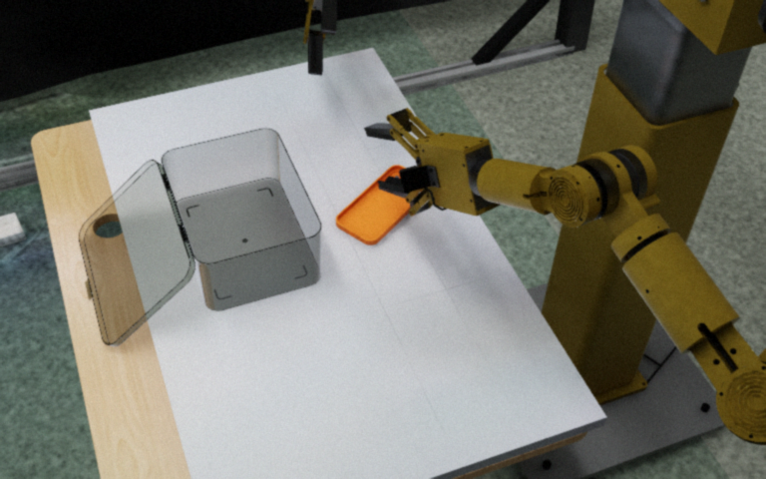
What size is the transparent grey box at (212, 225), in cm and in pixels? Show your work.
Real size ≈ 33.2 cm
Edge pixels: (84, 266), (308, 196)
Apparent size = √((308 − 84)² + (266 − 196)²) = 235 px
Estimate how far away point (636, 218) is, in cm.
95.7
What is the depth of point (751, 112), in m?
2.56
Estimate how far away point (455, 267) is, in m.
1.32
